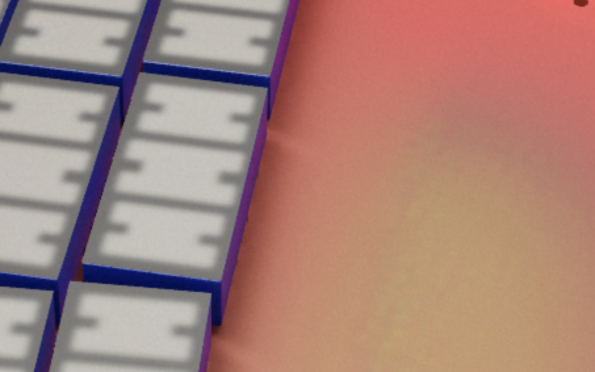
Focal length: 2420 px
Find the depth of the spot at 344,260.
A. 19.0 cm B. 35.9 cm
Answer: B
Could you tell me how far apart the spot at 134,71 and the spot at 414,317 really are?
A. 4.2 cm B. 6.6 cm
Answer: B
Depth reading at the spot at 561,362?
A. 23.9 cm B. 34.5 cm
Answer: B
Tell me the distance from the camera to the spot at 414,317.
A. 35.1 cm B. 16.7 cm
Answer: A
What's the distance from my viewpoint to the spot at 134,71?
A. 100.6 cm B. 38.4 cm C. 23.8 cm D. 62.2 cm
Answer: B
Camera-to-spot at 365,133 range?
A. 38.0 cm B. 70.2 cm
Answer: A
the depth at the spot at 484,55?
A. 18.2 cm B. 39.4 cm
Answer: B
